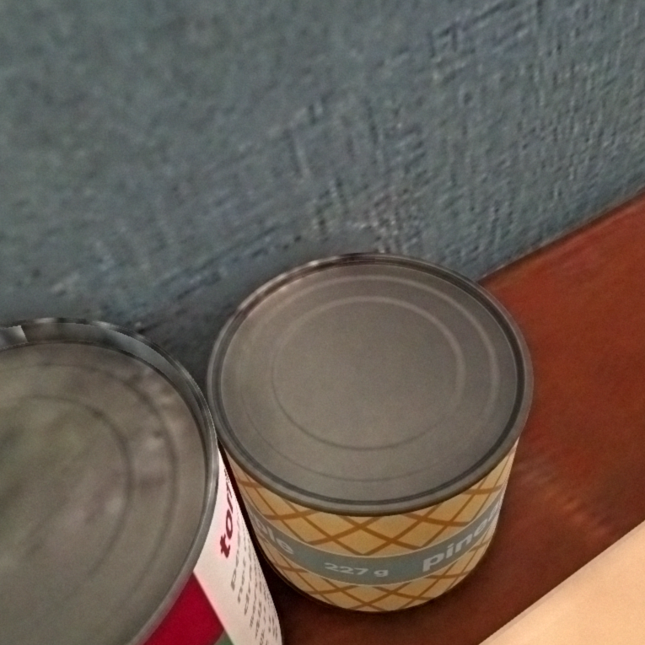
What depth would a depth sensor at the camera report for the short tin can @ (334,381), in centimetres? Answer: Around 13.4 centimeters
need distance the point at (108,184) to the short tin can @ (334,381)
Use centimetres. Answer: Around 5.8 centimeters
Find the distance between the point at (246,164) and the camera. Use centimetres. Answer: Around 14.3 centimeters
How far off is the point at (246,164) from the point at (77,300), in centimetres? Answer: Around 4.5 centimeters
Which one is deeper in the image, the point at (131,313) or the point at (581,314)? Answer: The point at (581,314)
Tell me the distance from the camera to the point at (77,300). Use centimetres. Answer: Around 14.0 centimeters
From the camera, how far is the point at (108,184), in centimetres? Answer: Around 12.8 centimeters
